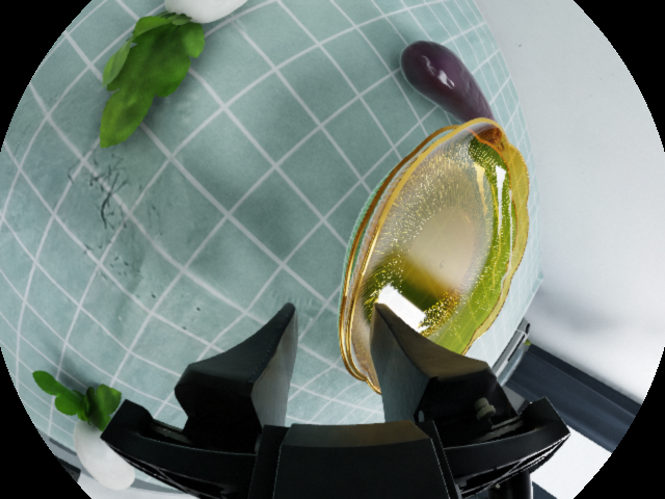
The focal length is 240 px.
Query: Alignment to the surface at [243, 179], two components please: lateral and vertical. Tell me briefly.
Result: It needs 0.05 m left and 0.07 m up.
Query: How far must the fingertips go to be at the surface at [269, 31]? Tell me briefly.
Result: About 0.18 m from the surface at [269, 31].
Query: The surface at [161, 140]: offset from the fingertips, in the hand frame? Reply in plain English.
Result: 0.09 m left, 0.10 m up and 0.01 m forward in the hand's frame.
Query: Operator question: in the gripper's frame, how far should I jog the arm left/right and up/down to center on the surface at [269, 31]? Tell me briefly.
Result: Go 0.04 m left and 0.17 m up.
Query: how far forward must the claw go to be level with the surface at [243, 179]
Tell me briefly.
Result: It's 0.03 m.
